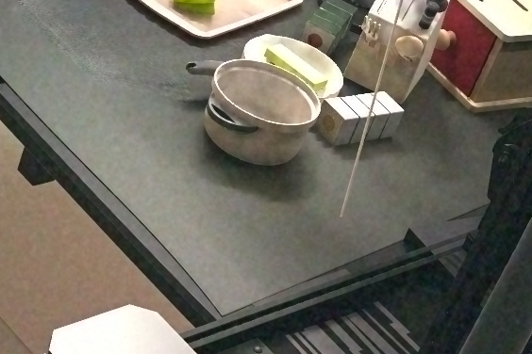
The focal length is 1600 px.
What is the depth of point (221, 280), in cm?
145.4
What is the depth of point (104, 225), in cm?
150.1
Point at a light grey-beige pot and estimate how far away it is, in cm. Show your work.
Location: (239, 120)
Opposite edges: (212, 89), (305, 135)
Size in the image = √((305 - 212)² + (135 - 89)²) = 104 px
Physical size ≈ 10.6 cm
Depth = focal length × physical size / size in the image = 1600 × 10.6 / 104 = 163.1 cm
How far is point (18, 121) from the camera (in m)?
1.579
